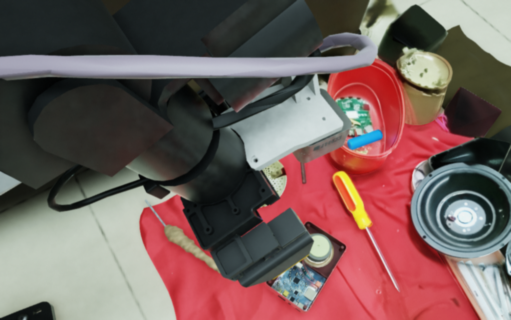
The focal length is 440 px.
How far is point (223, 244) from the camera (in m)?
0.301
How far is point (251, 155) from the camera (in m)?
0.293
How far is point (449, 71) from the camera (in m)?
0.674
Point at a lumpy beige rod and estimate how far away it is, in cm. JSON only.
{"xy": [179, 240], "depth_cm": 60.7}
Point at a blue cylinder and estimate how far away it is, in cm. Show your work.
Location: (358, 143)
Edges: (347, 145), (382, 133)
Apparent span = √((382 - 347)² + (145 - 133)²) = 37 px
True span ≈ 5.8 cm
Depth = focal length · true span / apparent span = 440 · 5.8 / 37 = 69.0 cm
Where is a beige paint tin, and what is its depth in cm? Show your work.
Location: (417, 77)
Edges: (417, 51), (434, 119)
Apparent span = √((434 - 417)² + (119 - 51)²) = 70 px
True span ≈ 11.4 cm
Depth = focal length · true span / apparent span = 440 · 11.4 / 70 = 71.7 cm
